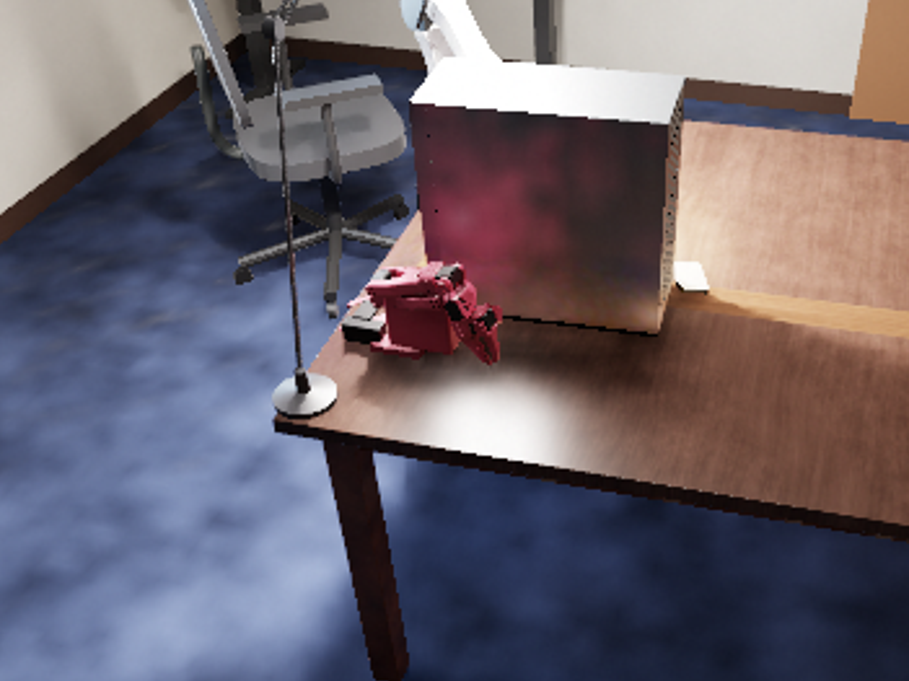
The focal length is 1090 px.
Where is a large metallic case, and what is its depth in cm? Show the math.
Location: (506, 138)
Edges: (417, 186), (677, 206)
Apparent size = sqrt((677 - 417)^2 + (206 - 186)^2) = 261 px
Actual size ≈ 42.9 cm
Distance = focal length * actual size / apparent size = 1090 * 42.9 / 261 = 179.2 cm
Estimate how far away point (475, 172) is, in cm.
175.2
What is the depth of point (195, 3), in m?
2.629
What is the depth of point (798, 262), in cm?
204.8
